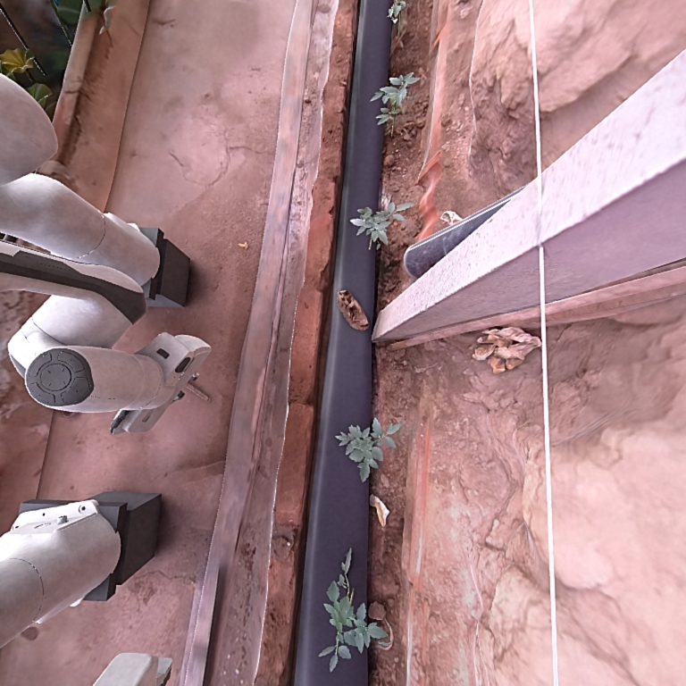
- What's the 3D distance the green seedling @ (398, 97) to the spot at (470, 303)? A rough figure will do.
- I get 57 centimetres.
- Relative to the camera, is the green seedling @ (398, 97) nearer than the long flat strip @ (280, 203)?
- Yes.
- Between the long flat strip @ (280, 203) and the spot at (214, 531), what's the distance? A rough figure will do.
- Approximately 85 centimetres.
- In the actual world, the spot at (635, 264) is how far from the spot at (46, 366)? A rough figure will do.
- Roughly 61 centimetres in a straight line.
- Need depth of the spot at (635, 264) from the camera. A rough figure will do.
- Roughly 25 centimetres from the viewpoint.
